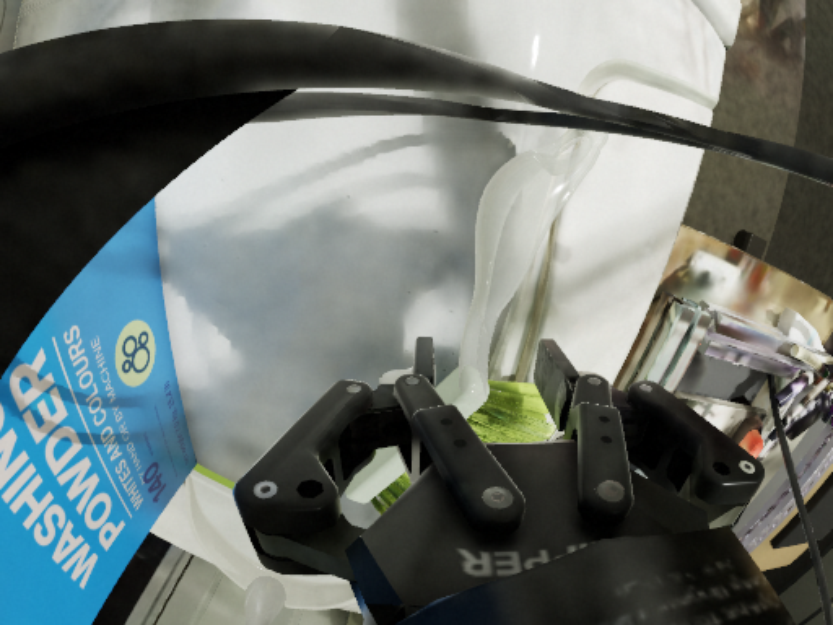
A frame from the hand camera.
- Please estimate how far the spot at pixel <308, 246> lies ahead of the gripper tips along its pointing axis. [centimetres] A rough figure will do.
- 3 cm
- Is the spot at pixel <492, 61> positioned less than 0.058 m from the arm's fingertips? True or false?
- false
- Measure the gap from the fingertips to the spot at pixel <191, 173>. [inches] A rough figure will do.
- 7 in
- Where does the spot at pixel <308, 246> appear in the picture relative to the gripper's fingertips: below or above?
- above
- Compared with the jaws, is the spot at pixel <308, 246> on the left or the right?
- left
